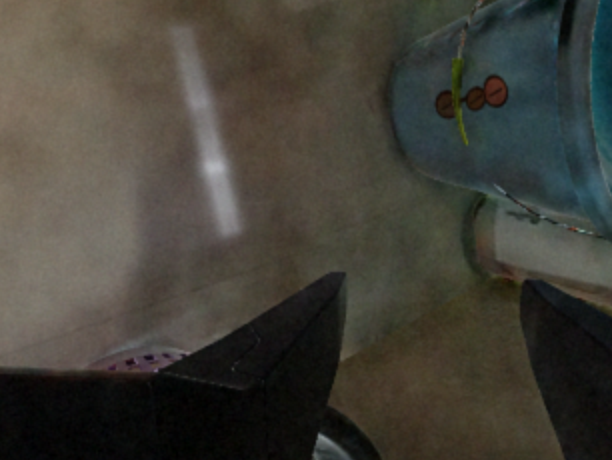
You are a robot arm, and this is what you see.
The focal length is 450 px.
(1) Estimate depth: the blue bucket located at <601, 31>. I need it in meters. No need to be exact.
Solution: 0.50 m
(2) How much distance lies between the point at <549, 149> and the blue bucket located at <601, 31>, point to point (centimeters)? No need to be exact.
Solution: 28 cm
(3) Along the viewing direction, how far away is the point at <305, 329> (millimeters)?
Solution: 79 mm
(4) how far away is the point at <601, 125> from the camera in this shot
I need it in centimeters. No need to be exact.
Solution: 55 cm
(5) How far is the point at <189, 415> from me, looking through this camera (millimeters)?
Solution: 48 mm
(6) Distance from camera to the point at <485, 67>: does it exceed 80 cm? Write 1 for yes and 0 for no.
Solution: 0
